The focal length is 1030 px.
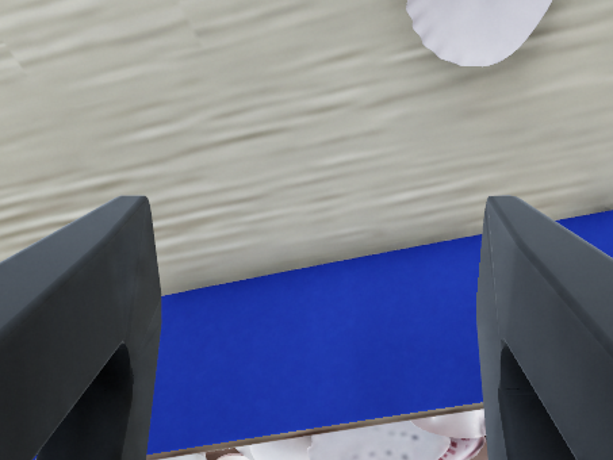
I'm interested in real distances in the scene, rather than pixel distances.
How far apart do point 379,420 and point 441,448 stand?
61 mm

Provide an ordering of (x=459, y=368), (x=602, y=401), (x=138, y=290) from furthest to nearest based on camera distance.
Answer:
(x=459, y=368)
(x=138, y=290)
(x=602, y=401)

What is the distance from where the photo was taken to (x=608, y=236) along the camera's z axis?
199 mm

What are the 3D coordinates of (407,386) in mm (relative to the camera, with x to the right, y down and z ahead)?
(19, 29, 191)

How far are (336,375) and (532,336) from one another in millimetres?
126

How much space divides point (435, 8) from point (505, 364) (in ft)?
0.299

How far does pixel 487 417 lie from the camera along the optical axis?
94mm

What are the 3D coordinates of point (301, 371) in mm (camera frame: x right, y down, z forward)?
(-1, 27, 201)

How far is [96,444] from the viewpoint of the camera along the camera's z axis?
0.086 metres

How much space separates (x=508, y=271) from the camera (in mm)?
82

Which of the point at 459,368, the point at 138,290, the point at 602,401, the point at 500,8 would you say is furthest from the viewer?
the point at 459,368

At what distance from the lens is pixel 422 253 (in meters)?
0.211

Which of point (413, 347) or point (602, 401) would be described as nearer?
point (602, 401)

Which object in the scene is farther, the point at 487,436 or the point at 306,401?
the point at 306,401

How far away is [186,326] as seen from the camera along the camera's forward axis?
21.9 centimetres

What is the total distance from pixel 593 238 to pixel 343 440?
0.265 ft

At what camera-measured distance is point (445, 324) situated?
19.7 cm

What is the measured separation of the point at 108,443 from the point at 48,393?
2.0 cm

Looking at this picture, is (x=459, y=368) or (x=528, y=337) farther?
(x=459, y=368)

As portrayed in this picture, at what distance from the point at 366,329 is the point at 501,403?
0.380ft

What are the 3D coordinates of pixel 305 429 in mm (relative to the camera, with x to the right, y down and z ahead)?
(0, 37, 193)

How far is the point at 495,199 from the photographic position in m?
0.092

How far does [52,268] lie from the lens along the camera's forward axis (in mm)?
71
